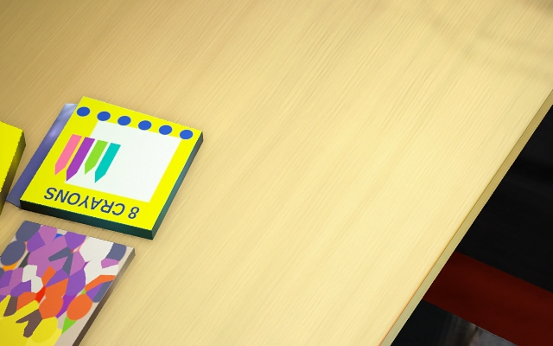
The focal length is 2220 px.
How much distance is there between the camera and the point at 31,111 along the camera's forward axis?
250.7 centimetres

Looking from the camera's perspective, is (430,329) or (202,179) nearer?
(202,179)

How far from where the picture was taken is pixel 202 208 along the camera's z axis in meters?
2.41

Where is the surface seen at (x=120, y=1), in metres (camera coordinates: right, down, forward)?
(-0.183, -0.202, 2.615)

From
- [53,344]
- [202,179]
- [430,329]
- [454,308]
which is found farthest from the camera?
[454,308]

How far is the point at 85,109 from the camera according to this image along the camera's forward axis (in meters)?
2.48

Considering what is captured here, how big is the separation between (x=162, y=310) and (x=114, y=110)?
0.901 ft

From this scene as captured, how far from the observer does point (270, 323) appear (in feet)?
7.56

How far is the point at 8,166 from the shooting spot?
2420 mm

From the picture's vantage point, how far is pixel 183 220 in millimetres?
2397

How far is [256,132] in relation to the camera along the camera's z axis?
8.119 ft

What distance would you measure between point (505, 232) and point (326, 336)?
1.07 metres

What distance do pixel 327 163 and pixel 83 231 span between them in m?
0.28

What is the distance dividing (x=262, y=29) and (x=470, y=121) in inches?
10.87

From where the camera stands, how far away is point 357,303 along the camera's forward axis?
7.602 feet

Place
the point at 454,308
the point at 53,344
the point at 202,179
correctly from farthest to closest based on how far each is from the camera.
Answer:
the point at 454,308 → the point at 202,179 → the point at 53,344

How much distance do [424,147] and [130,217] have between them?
1.105 feet

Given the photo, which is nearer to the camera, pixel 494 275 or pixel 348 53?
pixel 348 53

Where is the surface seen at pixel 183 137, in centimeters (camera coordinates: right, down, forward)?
(-10.2, -4.0, 245.1)

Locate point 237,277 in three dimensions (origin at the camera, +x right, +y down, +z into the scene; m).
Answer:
(-0.041, 0.110, 2.345)

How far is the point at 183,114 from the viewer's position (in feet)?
8.19

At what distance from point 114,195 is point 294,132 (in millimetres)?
219

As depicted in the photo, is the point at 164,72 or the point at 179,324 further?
the point at 164,72
